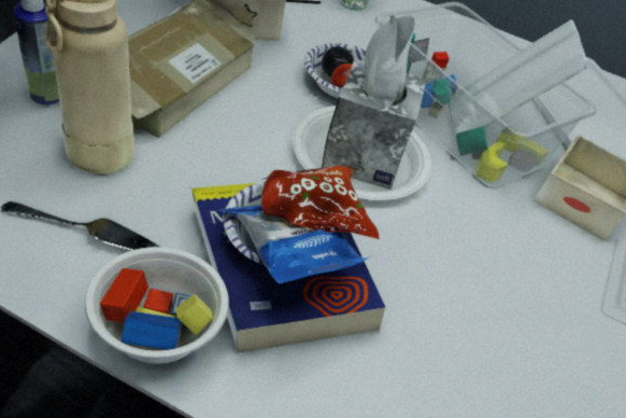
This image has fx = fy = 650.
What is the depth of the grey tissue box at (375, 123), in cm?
91.8
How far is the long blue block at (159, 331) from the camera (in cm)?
68.4
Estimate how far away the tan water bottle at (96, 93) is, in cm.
81.7
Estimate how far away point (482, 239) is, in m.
0.975
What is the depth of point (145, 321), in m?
0.707
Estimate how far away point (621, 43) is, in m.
2.330
